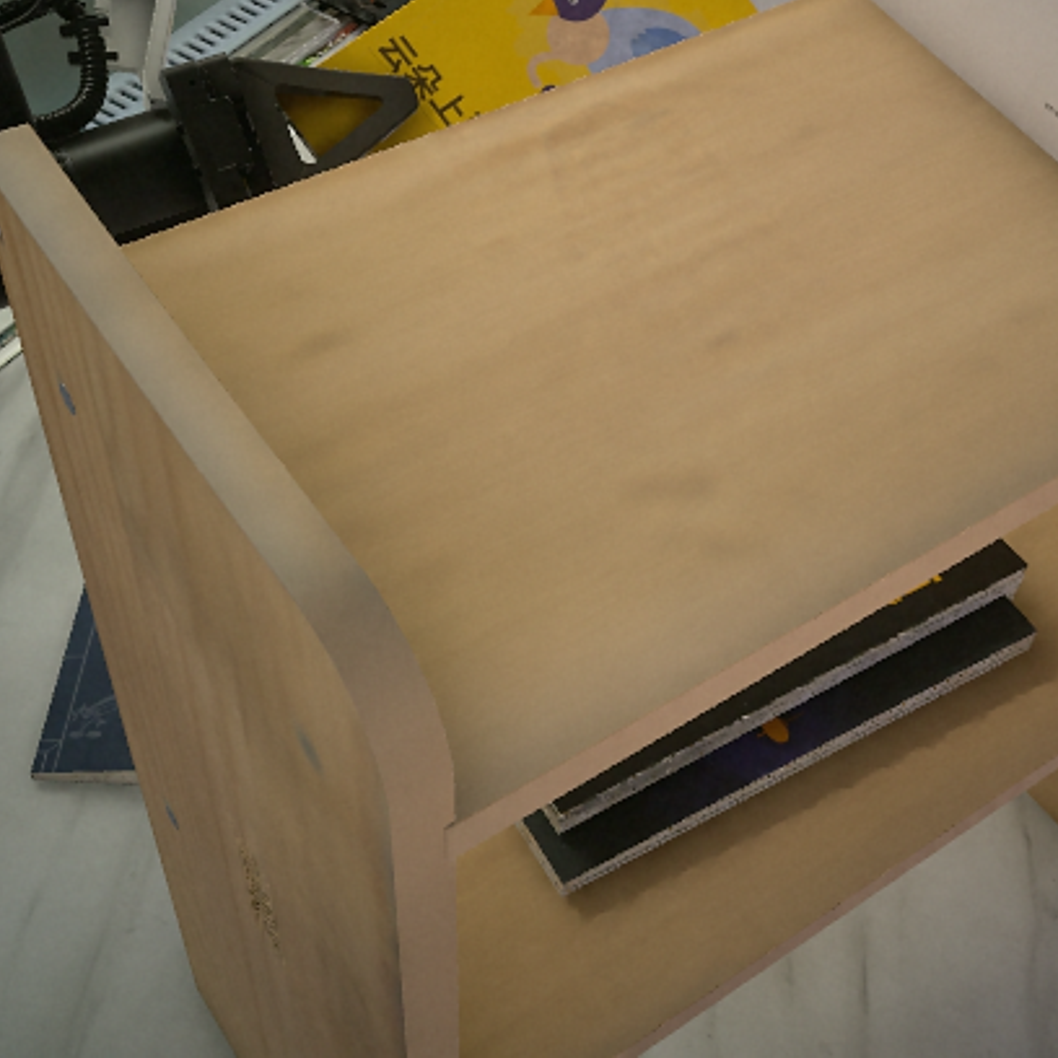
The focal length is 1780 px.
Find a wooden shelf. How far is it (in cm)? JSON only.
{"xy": [794, 320], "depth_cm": 49.3}
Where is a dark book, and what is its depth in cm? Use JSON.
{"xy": [934, 672], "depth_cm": 66.3}
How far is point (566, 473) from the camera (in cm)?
44.8
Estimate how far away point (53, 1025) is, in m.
0.767
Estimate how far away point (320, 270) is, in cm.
48.5
